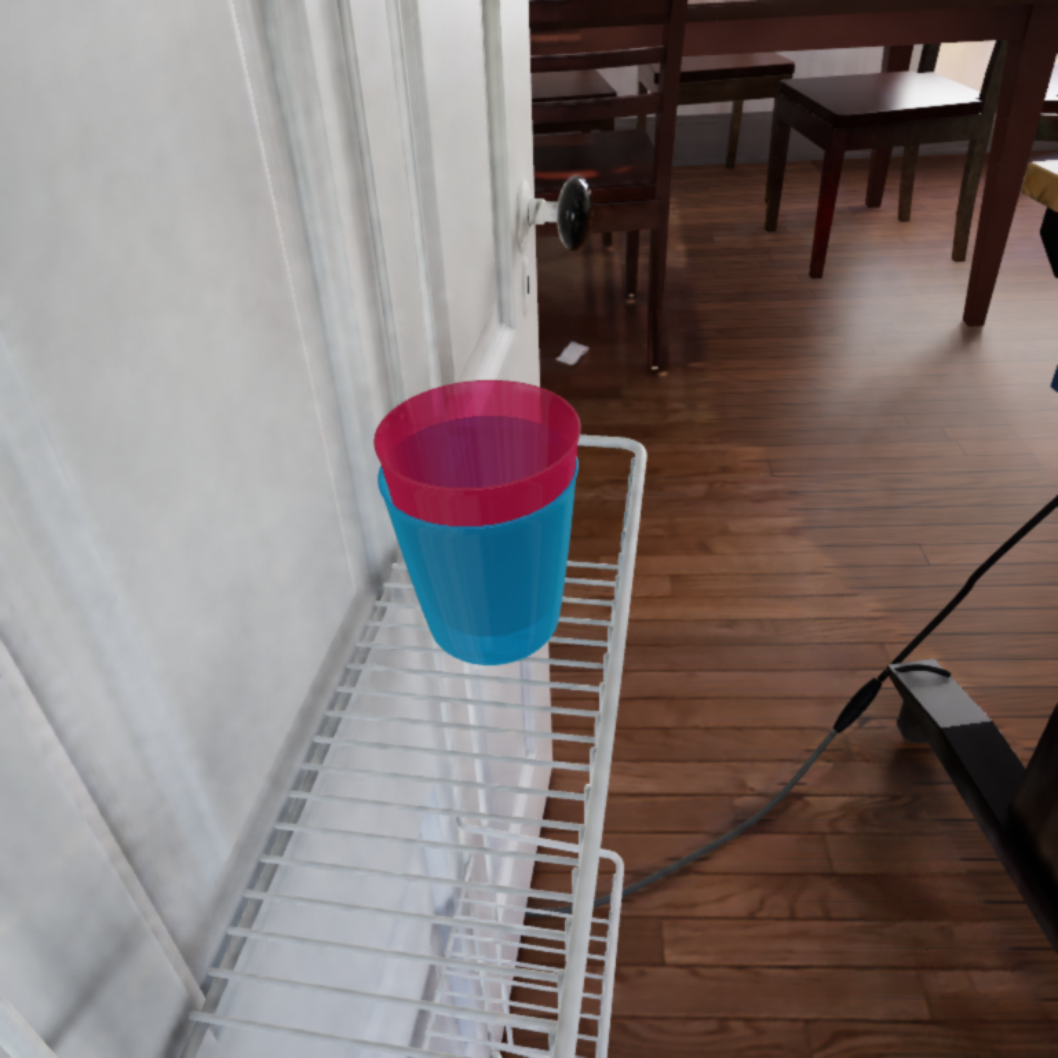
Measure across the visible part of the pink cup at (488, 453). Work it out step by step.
Real size ≈ 7.8 cm
Opposite edges: (376, 453), (577, 453)
Size in the image = 577 - 376 = 201 px
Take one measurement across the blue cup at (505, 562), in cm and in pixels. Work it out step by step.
Real size ≈ 6.3 cm
Opposite edges: (406, 566), (567, 560)
Size in the image = √((567 - 406)² + (566 - 560)²) = 161 px
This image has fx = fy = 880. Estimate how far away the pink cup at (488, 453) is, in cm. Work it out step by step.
Distance from the camera = focal length × real size / size in the image = 880 × 7.8 / 201 = 34.1 cm
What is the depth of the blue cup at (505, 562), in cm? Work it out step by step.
Distance from the camera = focal length × real size / size in the image = 880 × 6.3 / 161 = 34.4 cm
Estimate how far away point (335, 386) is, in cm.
37.4
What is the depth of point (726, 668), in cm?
139.0
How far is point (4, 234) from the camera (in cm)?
18.0
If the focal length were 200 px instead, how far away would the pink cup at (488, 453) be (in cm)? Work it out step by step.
Distance from the camera = focal length × real size / size in the image = 200 × 7.8 / 201 = 7.8 cm
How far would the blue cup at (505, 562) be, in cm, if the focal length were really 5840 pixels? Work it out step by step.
Distance from the camera = focal length × real size / size in the image = 5840 × 6.3 / 161 = 228.5 cm
